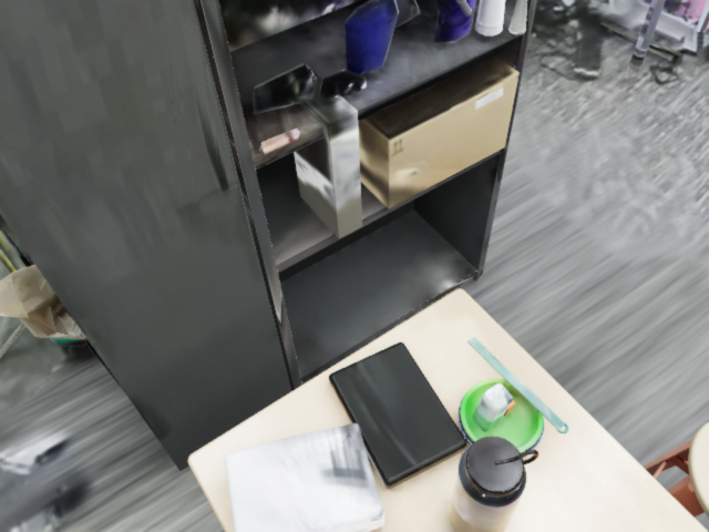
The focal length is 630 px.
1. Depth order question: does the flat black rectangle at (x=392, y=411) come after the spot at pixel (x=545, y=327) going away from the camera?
no
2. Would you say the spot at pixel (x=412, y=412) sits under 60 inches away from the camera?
yes
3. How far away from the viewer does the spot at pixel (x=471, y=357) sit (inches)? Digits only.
44.8
